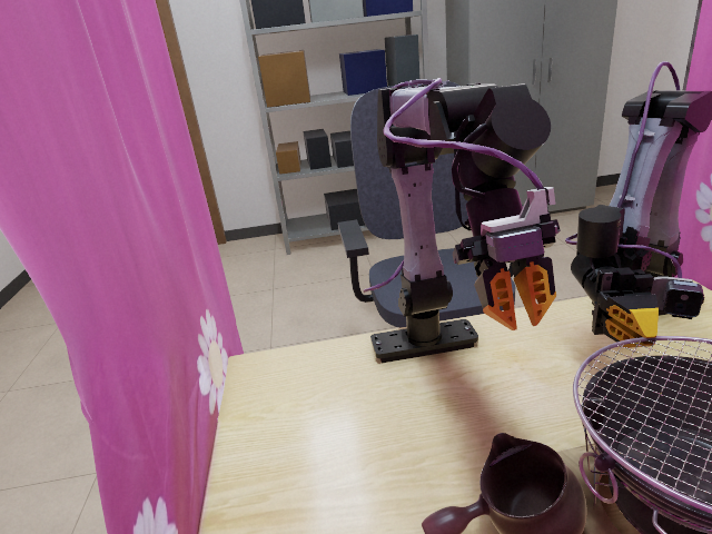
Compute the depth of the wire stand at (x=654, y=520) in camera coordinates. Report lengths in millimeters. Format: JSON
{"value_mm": 443}

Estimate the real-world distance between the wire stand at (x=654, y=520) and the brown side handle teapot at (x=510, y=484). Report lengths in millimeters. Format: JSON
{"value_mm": 194}

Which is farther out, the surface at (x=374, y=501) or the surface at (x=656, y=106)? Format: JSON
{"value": "surface at (x=656, y=106)"}

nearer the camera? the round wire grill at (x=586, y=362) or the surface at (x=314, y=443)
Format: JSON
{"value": "round wire grill at (x=586, y=362)"}

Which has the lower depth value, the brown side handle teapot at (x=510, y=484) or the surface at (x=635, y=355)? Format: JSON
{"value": "brown side handle teapot at (x=510, y=484)"}

